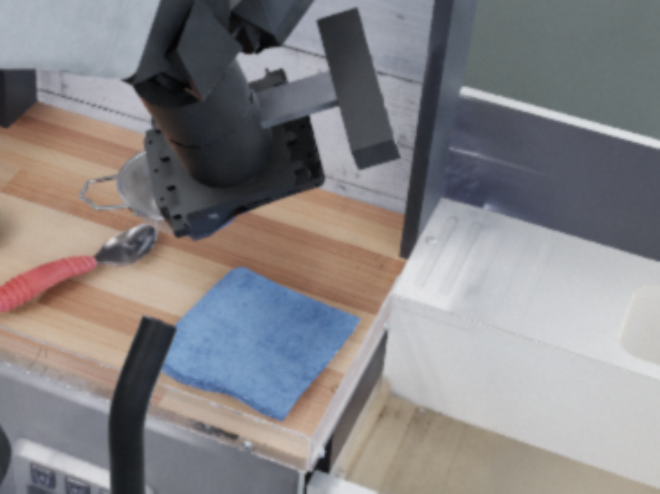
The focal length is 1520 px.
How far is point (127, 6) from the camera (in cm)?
70.6
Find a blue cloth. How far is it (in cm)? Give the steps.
Location: (244, 332)
Opposite edges: (185, 313), (320, 372)
Apparent span = √((320 − 185)² + (372 − 313)²) = 147 px
Real span ≈ 10.3 cm
Distance = focal length × real span / apparent span = 1520 × 10.3 / 147 = 106.5 cm
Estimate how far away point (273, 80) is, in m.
0.913
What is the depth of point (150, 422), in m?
1.030
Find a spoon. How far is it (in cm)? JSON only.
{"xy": [132, 251], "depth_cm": 108.4}
